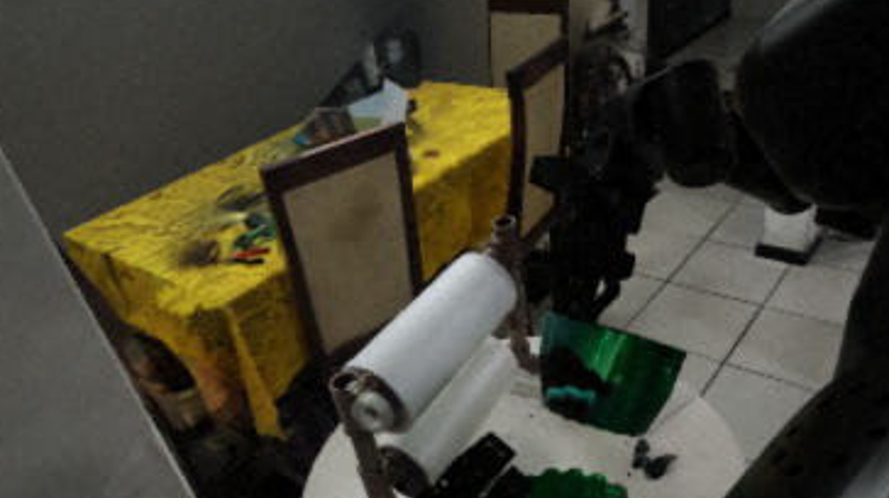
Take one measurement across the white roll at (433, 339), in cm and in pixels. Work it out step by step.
Actual size ≈ 9.4 cm
Edge pixels: (404, 310), (461, 367)
Size in pixels = √((461 - 404)² + (367 - 310)²) = 81 px
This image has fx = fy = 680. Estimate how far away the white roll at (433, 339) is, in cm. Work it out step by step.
Distance = focal length × actual size / size in pixels = 680 × 9.4 / 81 = 78.9 cm
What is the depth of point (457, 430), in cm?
82.6
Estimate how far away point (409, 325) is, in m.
0.769
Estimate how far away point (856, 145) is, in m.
0.355
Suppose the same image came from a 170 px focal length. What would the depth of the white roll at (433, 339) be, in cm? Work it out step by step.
Distance = focal length × actual size / size in pixels = 170 × 9.4 / 81 = 19.7 cm
